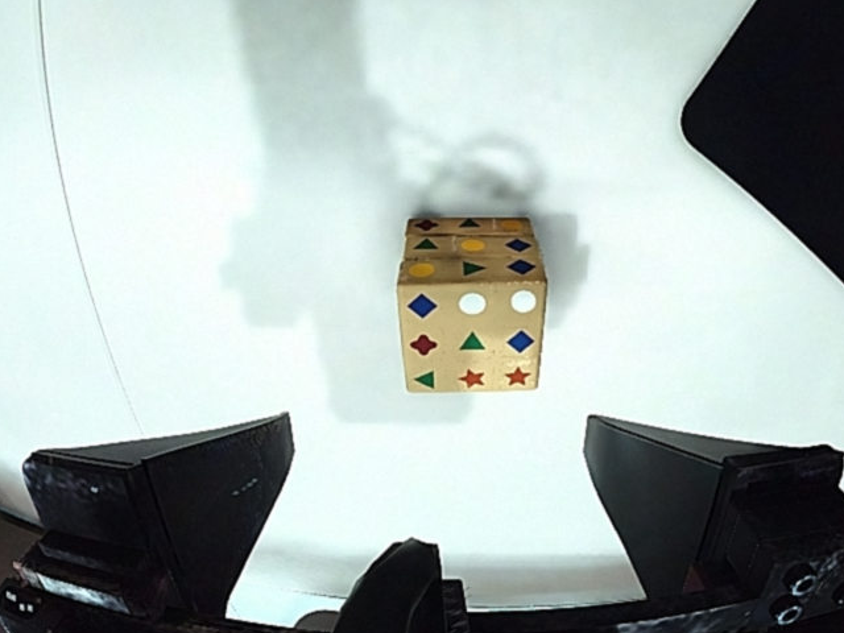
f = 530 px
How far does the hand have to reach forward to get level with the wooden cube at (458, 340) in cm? about 5.9 centimeters
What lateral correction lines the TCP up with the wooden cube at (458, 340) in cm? 0.6 centimeters to the right
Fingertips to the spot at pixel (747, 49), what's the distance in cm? about 20.3 centimeters
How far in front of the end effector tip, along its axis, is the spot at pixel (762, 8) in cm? about 6.6 centimeters
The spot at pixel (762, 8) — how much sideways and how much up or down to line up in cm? 14.1 centimeters to the right, then 15.2 centimeters up
